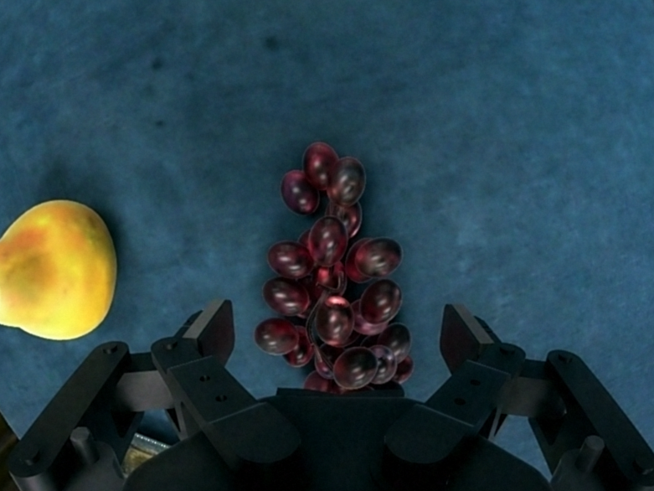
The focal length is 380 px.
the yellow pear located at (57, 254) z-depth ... 140 millimetres.
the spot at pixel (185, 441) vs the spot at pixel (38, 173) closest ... The spot at pixel (185, 441).
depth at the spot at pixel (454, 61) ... 168 millimetres.
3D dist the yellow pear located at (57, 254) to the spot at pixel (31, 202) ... 91 millimetres.
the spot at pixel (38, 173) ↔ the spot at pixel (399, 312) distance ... 235 millimetres.
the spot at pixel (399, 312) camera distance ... 198 millimetres.
